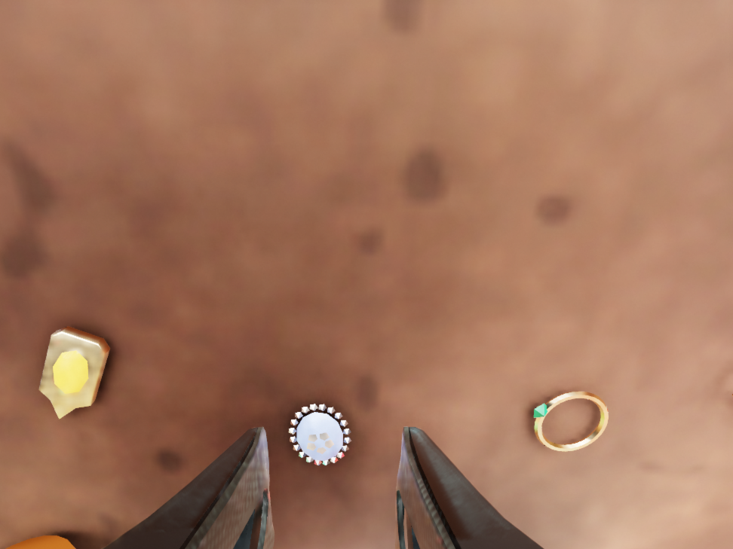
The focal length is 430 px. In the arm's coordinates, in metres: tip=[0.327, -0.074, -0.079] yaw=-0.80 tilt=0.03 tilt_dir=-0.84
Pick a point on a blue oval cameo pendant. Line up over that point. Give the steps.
Blue oval cameo pendant: pixel (316, 432)
Spot straight below the gripper: (331, 397)
Offset right in the image ≈ -0.003 m
Offset up in the image ≈ -0.006 m
Image right, in the arm's axes = (cos(yaw), sin(yaw)) = (cos(-0.80), sin(-0.80)) = (0.697, -0.717)
Image up, in the arm's axes = (-sin(yaw), cos(yaw)) = (0.717, 0.697)
Move = offset right × image right + offset up × image up = -0.003 × (0.697, -0.717) + (-0.006) × (0.717, 0.697) = (-0.006, -0.002) m
New position = tip + move = (0.327, -0.074) + (-0.006, -0.002) = (0.321, -0.076) m
Length of the move = √((-0.006)² + (-0.002)²) = 0.006 m
Lined up already (within 0.02 m)? 0.006 < 0.02, so yes
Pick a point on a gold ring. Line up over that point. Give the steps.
Gold ring: pixel (578, 445)
Spot straight below the gripper: (331, 397)
Offset right in the image ≈ 0.065 m
Offset up in the image ≈ -0.015 m
Image right, in the arm's axes = (cos(yaw), sin(yaw)) = (cos(-0.80), sin(-0.80)) = (0.697, -0.717)
Image up, in the arm's axes = (-sin(yaw), cos(yaw)) = (0.717, 0.697)
Move = offset right × image right + offset up × image up = 0.065 × (0.697, -0.717) + (-0.015) × (0.717, 0.697) = (0.035, -0.057) m
New position = tip + move = (0.327, -0.074) + (0.035, -0.057) = (0.362, -0.131) m
Length of the move = √(0.035² + (-0.057)²) = 0.067 m
Lined up already (within 0.02 m)? 0.067 ≥ 0.02, so no
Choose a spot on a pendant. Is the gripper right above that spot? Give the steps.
Pendant: pixel (79, 371)
Spot straight below the gripper: (331, 397)
Offset right in the image ≈ -0.057 m
Offset up in the image ≈ 0.012 m
Image right, in the arm's axes = (cos(yaw), sin(yaw)) = (cos(-0.80), sin(-0.80)) = (0.697, -0.717)
Image up, in the arm's axes = (-sin(yaw), cos(yaw)) = (0.717, 0.697)
Move = offset right × image right + offset up × image up = -0.057 × (0.697, -0.717) + 0.012 × (0.717, 0.697) = (-0.031, 0.049) m
New position = tip + move = (0.327, -0.074) + (-0.031, 0.049) = (0.296, -0.025) m
Length of the move = √((-0.031)² + 0.049²) = 0.058 m
Lined up (within 0.02 m)? 0.058 ≥ 0.02, so no
